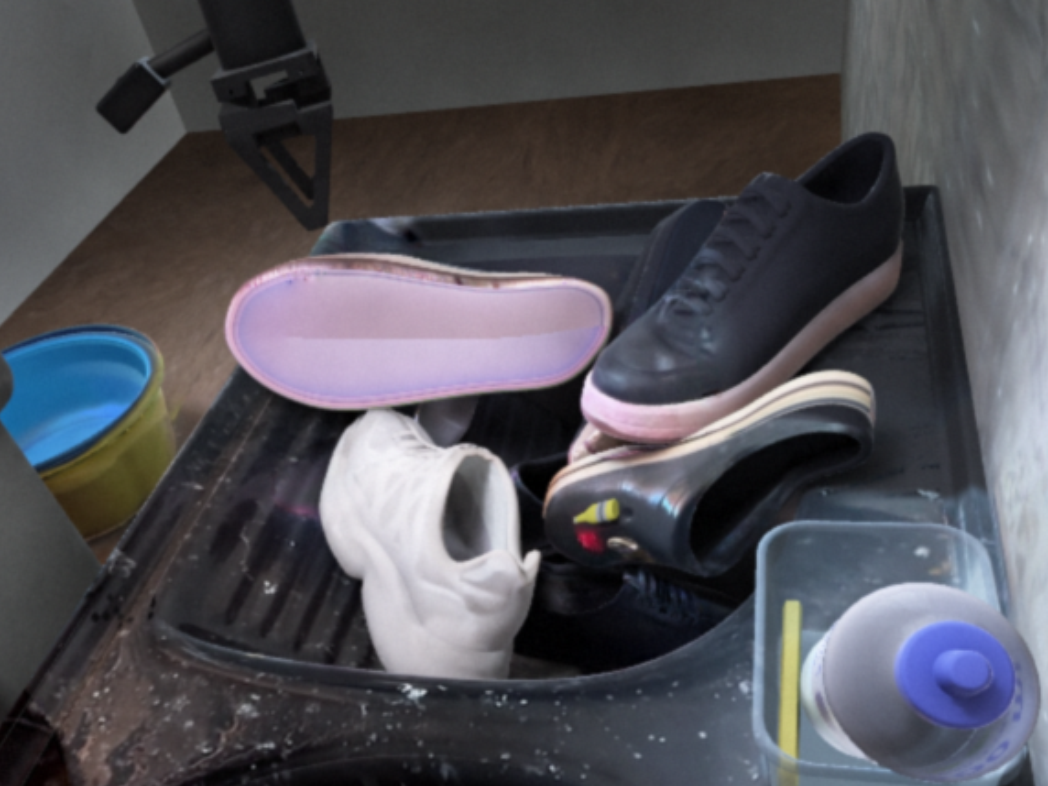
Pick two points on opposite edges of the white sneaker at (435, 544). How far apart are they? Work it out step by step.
Physical size: about 12.1 cm
Endpoints: (350, 577), (518, 514)
Size in pixels = sqrt((518 - 350)^2 + (577 - 514)^2) = 179 px
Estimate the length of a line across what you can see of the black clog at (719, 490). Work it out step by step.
Physical size: about 8.2 cm
Endpoints: (698, 432), (743, 555)
Size in pixels = sqrt((743 - 698)^2 + (555 - 432)^2) = 131 px
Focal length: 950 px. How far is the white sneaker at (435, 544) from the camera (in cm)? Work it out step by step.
Distance = focal length * physical size / size in pixels = 950 * 12.1 / 179 = 64.2 cm
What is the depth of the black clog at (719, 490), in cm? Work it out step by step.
Distance = focal length * physical size / size in pixels = 950 * 8.2 / 131 = 59.5 cm
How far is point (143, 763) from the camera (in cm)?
51.4
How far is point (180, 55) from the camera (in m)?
0.600
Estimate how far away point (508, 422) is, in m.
0.847
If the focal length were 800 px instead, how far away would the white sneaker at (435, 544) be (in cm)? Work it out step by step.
Distance = focal length * physical size / size in pixels = 800 * 12.1 / 179 = 54.1 cm
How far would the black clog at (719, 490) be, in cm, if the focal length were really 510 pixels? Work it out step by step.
Distance = focal length * physical size / size in pixels = 510 * 8.2 / 131 = 31.9 cm
